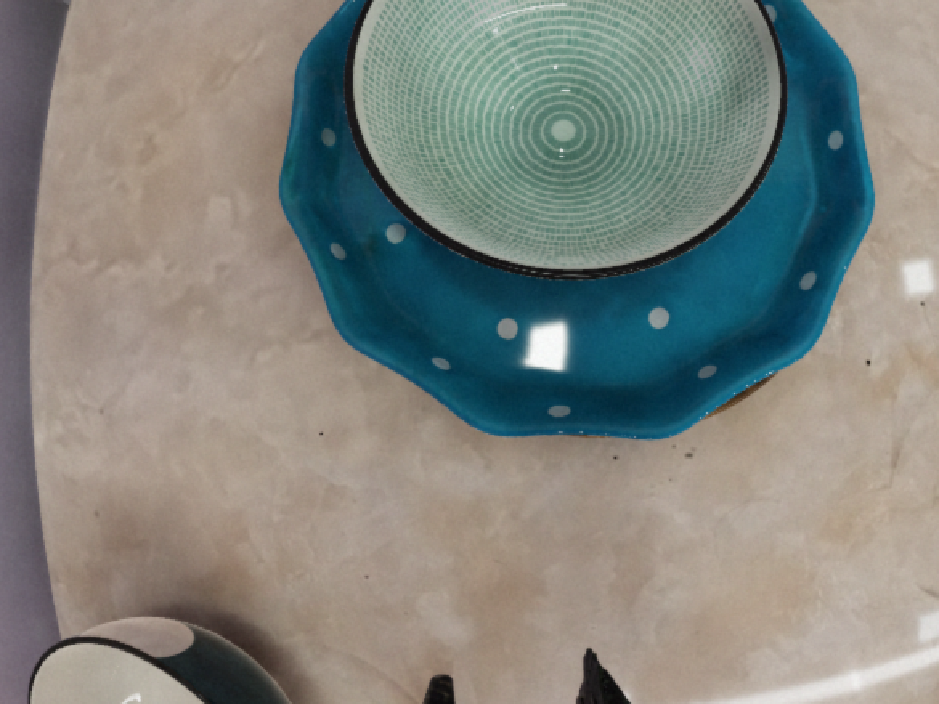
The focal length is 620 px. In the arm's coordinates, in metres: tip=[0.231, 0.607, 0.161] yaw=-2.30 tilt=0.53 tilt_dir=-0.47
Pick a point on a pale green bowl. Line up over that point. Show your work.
Pale green bowl: at (514, 56)
Where the gripper would land: (538, 532)
Gap right in the image ≈ -0.005 m
Gap up in the image ≈ 0.157 m
Image right, in the arm's axes = (cos(yaw), sin(yaw)) = (cos(-2.30), sin(-2.30)) = (-0.666, -0.746)
Image up, in the arm's axes = (-sin(yaw), cos(yaw)) = (0.746, -0.666)
Move = gap right · image right + gap up · image up = -0.005 · (-0.666, -0.746) + 0.157 · (0.746, -0.666) = (0.120, -0.101) m
New position = tip + move = (0.231, 0.607) + (0.120, -0.101) = (0.351, 0.506) m
Distance to move = √(0.120² + (-0.101)²) = 0.157 m
Lined up before the move (within 0.02 m)? 0.157 ≥ 0.02, so no
